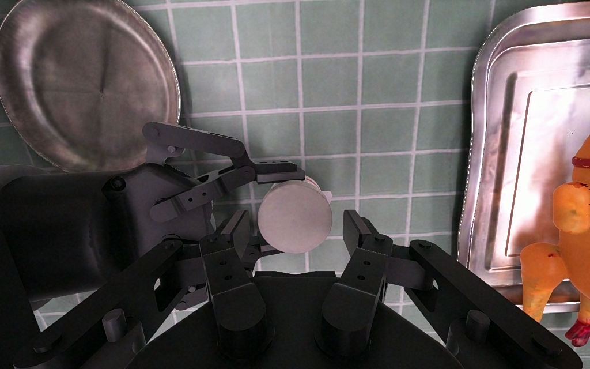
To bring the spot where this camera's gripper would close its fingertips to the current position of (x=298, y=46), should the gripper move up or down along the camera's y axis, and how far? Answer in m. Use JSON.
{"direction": "up", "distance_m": 0.132}

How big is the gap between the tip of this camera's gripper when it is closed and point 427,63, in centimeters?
15.9

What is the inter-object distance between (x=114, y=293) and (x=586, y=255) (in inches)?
11.02

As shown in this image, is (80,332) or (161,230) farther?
(161,230)

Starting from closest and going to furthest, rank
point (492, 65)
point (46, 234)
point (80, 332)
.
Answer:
point (80, 332) < point (46, 234) < point (492, 65)

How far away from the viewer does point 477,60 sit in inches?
6.34

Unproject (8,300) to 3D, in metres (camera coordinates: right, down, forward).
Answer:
(-0.116, 0.047, 0.092)

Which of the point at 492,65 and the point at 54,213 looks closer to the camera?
the point at 54,213

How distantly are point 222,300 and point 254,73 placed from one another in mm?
168

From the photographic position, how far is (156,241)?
151 millimetres

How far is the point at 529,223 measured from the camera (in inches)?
8.21

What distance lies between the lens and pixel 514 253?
217 millimetres

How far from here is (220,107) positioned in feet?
0.611

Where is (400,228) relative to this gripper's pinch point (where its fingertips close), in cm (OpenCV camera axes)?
(9.7, 1.4, 5.8)

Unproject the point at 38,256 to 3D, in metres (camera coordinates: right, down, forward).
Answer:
(-0.125, 0.035, 0.111)

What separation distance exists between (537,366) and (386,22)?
0.660 feet

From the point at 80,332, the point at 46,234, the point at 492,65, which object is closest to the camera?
the point at 80,332

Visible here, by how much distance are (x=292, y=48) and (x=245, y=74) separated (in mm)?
42

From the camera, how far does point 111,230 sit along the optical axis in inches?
5.07

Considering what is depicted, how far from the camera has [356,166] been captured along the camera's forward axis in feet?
0.647

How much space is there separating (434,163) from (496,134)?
52 mm

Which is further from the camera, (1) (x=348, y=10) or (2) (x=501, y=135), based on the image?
(2) (x=501, y=135)

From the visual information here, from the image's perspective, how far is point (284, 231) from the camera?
16.1 cm

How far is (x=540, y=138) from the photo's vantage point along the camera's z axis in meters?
0.189

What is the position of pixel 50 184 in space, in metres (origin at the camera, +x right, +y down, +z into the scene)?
(-0.133, 0.000, 0.123)

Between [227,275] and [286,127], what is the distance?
0.139m

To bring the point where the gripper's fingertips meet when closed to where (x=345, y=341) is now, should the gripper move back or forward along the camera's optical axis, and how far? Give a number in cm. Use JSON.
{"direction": "back", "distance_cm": 10.1}
